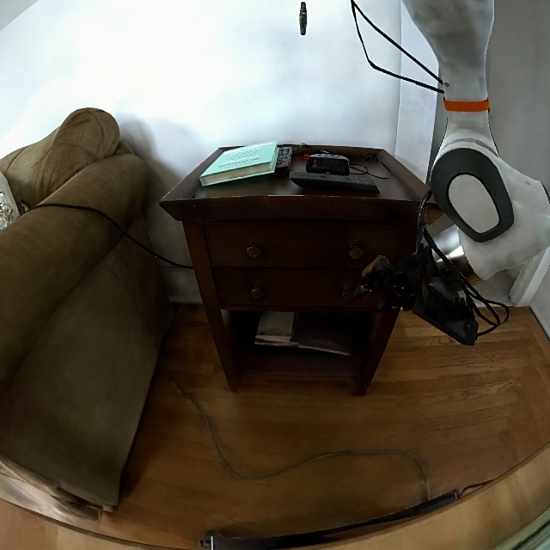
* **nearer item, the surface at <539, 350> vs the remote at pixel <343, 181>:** remote at pixel <343, 181>
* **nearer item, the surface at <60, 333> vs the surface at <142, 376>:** surface at <60, 333>
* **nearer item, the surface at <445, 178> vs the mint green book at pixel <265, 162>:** surface at <445, 178>
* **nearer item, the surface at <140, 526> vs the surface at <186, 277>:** surface at <140, 526>
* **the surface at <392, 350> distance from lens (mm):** 988
